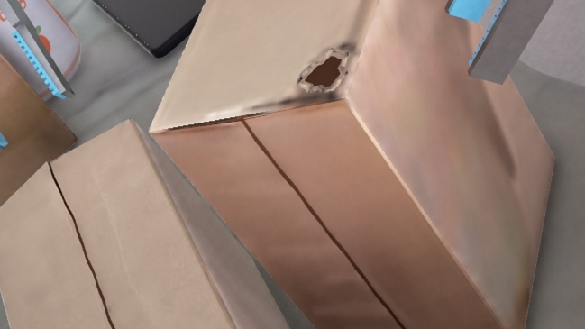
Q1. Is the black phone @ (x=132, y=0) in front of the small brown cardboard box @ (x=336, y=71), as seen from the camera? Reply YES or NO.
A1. NO

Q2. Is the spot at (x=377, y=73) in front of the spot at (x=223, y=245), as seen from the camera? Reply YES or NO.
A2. YES

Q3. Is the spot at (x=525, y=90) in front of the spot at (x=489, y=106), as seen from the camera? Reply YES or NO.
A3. NO

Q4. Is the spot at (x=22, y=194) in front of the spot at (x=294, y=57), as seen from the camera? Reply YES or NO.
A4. NO

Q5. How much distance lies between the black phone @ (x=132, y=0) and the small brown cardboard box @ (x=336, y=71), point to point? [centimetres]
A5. About 59.1 centimetres

